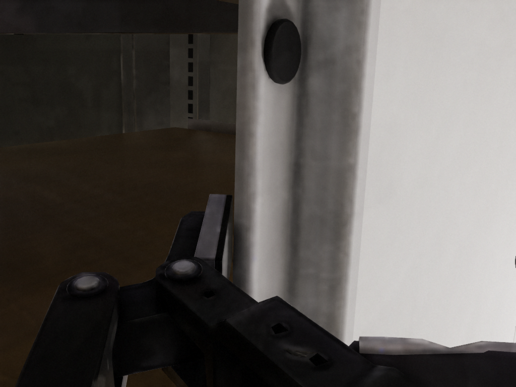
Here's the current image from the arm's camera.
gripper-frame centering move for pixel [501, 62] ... 10.0 cm right; 1.6 cm up
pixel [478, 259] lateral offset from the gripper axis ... 10.6 cm right
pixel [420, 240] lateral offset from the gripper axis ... 2.8 cm right
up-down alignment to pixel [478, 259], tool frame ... 10.8 cm down
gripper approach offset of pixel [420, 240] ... 3.0 cm
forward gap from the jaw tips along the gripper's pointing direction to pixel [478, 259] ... 14.4 cm
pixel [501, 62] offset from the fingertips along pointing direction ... 15.4 cm
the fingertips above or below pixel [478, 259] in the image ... above
